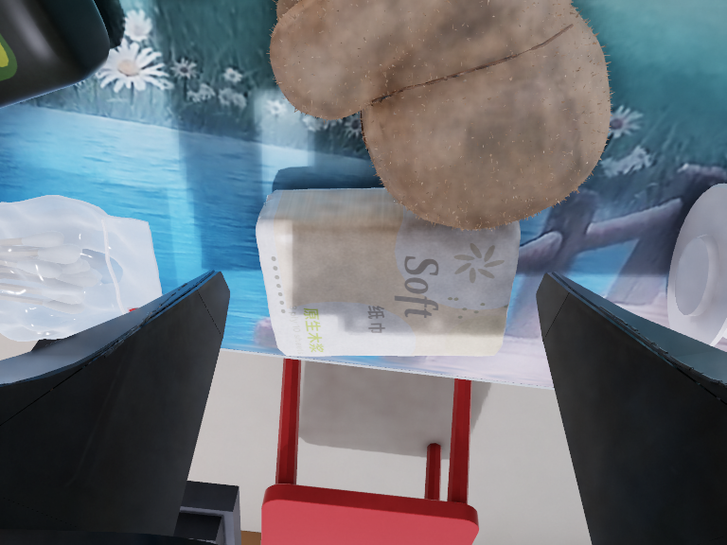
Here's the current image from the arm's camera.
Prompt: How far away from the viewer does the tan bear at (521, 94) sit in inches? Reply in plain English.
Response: The tan bear at (521, 94) sits about 3.5 inches away.

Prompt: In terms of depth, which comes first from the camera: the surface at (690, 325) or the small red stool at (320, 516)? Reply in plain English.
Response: I'd say the surface at (690, 325).

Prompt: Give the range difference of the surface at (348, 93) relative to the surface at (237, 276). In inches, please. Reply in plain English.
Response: Looks like -3.1 inches.

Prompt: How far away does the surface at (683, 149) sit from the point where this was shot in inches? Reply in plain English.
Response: Looks like 5.4 inches.

